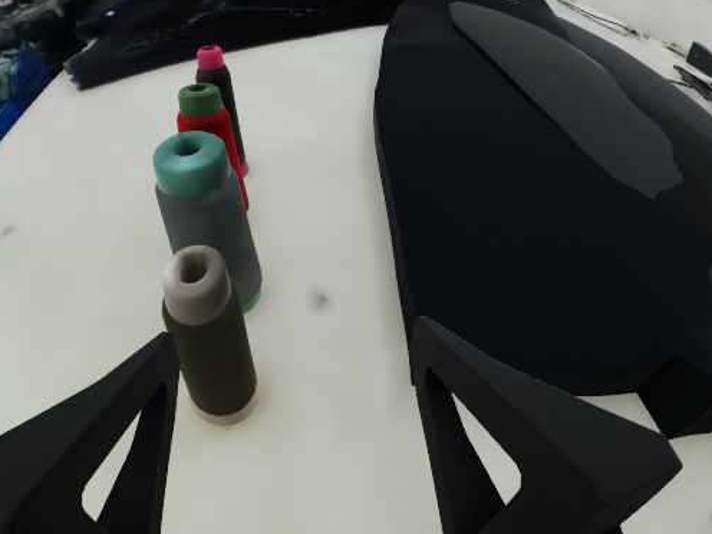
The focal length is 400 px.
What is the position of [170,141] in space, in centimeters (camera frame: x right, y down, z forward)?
(-9.0, -6.1, 17.4)

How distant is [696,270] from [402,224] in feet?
0.778

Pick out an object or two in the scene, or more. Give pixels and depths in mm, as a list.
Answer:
- dark thread cone (201, 292): 128 mm
- black garment (607, 119): 358 mm

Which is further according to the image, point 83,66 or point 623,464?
point 83,66

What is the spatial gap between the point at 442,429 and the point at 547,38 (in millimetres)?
665

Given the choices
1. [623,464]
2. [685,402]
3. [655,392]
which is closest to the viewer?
[623,464]

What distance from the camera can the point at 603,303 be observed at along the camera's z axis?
215 millimetres

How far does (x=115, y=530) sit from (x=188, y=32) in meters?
0.760

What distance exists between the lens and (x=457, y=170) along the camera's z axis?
305mm

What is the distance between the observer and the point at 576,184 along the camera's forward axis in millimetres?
290

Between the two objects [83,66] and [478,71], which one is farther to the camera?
[83,66]

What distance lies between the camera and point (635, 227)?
25.7 centimetres

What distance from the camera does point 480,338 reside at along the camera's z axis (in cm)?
20.7

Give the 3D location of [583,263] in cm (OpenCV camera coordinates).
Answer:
(15.0, 0.1, 23.6)

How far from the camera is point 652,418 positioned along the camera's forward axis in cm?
20.4

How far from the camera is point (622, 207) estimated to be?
0.272m

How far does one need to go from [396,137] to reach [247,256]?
0.191 meters

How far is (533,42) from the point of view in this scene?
495mm
